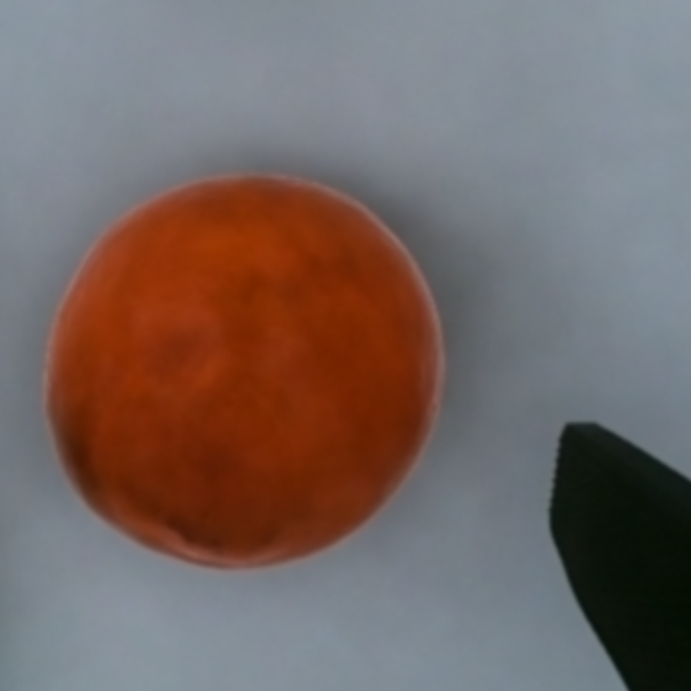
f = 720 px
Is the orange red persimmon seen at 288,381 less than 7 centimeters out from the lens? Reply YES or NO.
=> NO
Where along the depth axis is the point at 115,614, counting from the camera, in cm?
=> 17.4 centimeters
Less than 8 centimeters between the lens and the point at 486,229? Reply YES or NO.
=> NO
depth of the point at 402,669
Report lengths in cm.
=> 18.8 centimeters
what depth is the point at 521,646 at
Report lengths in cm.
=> 19.1 centimeters
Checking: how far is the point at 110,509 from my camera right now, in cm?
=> 11.9 centimeters
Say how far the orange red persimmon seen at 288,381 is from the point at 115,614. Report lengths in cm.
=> 9.7 centimeters
